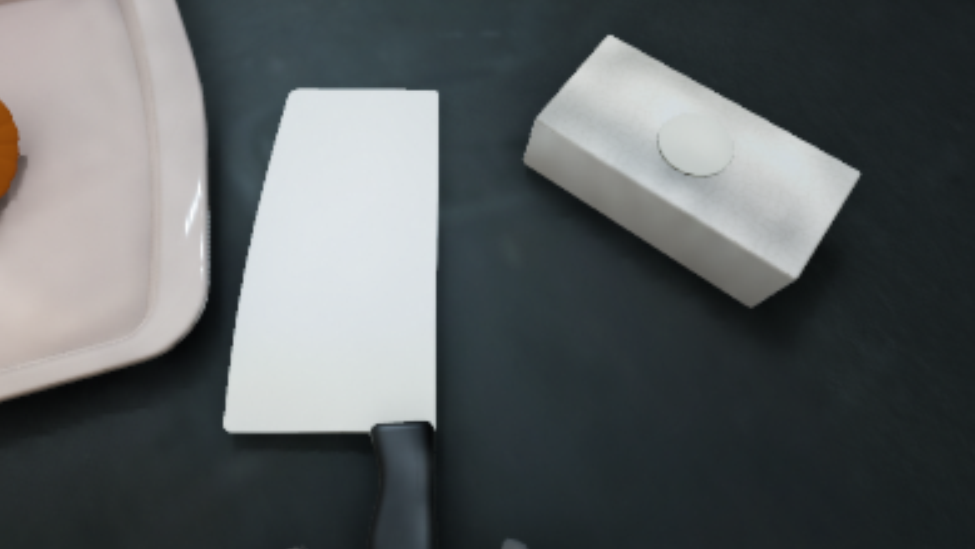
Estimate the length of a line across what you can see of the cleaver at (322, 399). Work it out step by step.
Actual size ≈ 5.1 cm
Endpoints: (226, 399), (436, 399)
Size in pixels = 436 − 226 = 210 px
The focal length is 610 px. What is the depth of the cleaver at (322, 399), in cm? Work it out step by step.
Depth = focal length × actual size ÷ size in pixels = 610 × 5.1 ÷ 210 = 14.8 cm
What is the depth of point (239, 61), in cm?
19.7
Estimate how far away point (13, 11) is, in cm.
20.4
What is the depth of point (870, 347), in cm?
15.5
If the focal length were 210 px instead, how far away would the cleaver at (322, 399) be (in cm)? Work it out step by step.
Depth = focal length × actual size ÷ size in pixels = 210 × 5.1 ÷ 210 = 5.1 cm
